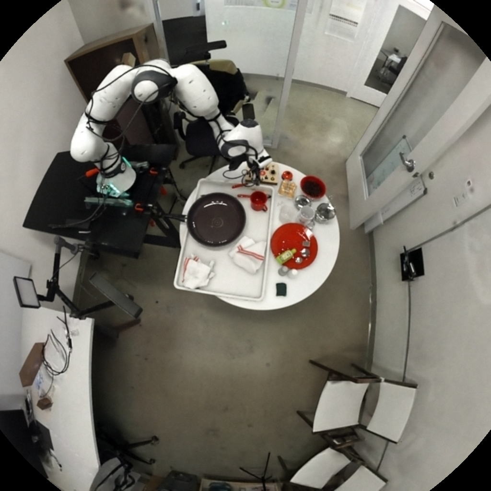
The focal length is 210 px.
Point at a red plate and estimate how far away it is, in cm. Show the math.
Position in the image: (300, 233)
Edges: (277, 228), (311, 263)
Apparent size = sqrt((311 - 277)**2 + (263 - 228)**2) = 49 px
Physical size ~ 25.7 cm
Distance = focal length * physical size / apparent size = 210 * 25.7 / 49 = 110.1 cm
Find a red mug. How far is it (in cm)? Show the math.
Position in the image: (255, 197)
Edges: (258, 190), (258, 211)
Apparent size = 211 - 190 = 21 px
Physical size ~ 11.3 cm
Distance = focal length * physical size / apparent size = 210 * 11.3 / 21 = 113.0 cm
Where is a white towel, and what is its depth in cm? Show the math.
Position in the image: (253, 252)
Edges: (236, 243), (262, 260)
Apparent size = sqrt((262 - 236)**2 + (260 - 243)**2) = 31 px
Physical size ~ 16.3 cm
Distance = focal length * physical size / apparent size = 210 * 16.3 / 31 = 110.4 cm
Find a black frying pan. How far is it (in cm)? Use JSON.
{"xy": [211, 213], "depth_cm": 114.0}
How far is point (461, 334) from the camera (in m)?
0.648
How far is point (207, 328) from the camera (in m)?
1.636
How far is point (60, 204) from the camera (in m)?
0.878
